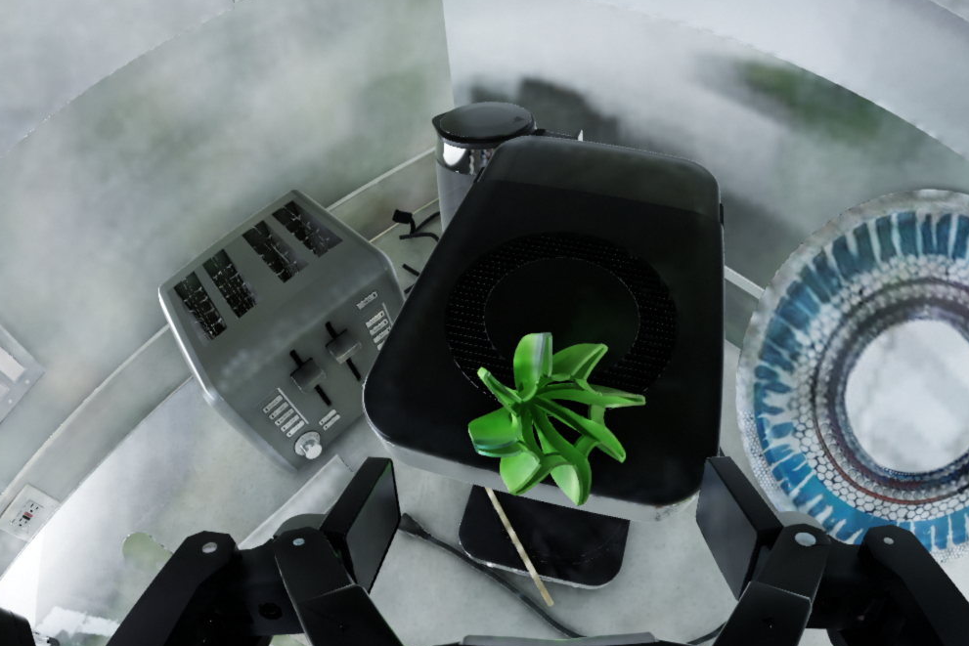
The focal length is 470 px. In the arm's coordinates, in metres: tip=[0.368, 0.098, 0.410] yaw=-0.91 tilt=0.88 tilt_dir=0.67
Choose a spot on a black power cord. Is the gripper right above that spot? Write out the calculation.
Black power cord: at (419, 531)
Going straight down, the gripper lands at: (545, 592)
Offset right in the picture ≈ -0.136 m
Offset up in the picture ≈ 0.064 m
Picture right, in the arm's axes = (cos(yaw), sin(yaw)) = (cos(-0.91), sin(-0.91)) = (0.614, -0.790)
Picture up, in the arm's axes = (-sin(yaw), cos(yaw)) = (0.790, 0.614)
Move = offset right · picture right + offset up · picture up = -0.136 · (0.614, -0.790) + 0.064 · (0.790, 0.614) = (-0.033, 0.147) m
Target = tip + move = (0.368, 0.098) + (-0.033, 0.147) = (0.335, 0.245) m
Distance to move = √((-0.033)² + 0.147²) = 0.151 m
Lined up (within 0.02 m)? 0.151 ≥ 0.02, so no
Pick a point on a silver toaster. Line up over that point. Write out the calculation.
Silver toaster: at (266, 312)
Going straight down, the gripper lands at: (545, 592)
Offset right in the picture ≈ -0.287 m
Offset up in the picture ≈ 0.231 m
Picture right, in the arm's axes = (cos(yaw), sin(yaw)) = (cos(-0.91), sin(-0.91)) = (0.614, -0.790)
Picture up, in the arm's axes = (-sin(yaw), cos(yaw)) = (0.790, 0.614)
Move = offset right · picture right + offset up · picture up = -0.287 · (0.614, -0.790) + 0.231 · (0.790, 0.614) = (0.006, 0.369) m
Target = tip + move = (0.368, 0.098) + (0.006, 0.369) = (0.374, 0.467) m
Distance to move = √(0.006² + 0.369²) = 0.369 m
Lined up to begin with (within 0.02 m)? 0.369 ≥ 0.02, so no
